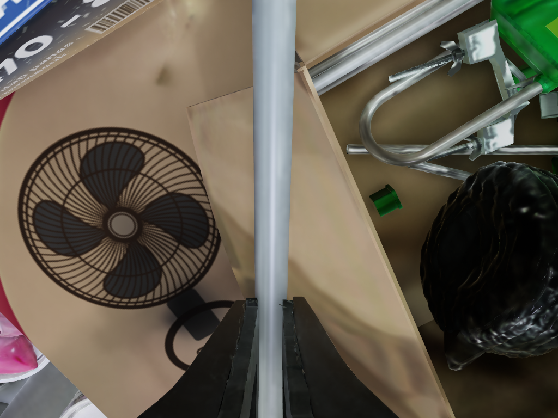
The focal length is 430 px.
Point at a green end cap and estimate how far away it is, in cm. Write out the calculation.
Pixel: (380, 199)
Opposite edges: (373, 206), (397, 195)
Apparent span = √((397 - 373)² + (206 - 195)²) = 26 px
Physical span ≈ 1.7 cm
Depth = focal length · physical span / apparent span = 430 · 1.7 / 26 = 28.1 cm
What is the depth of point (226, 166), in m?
0.19
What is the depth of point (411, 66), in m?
0.26
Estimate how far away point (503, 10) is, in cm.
22.8
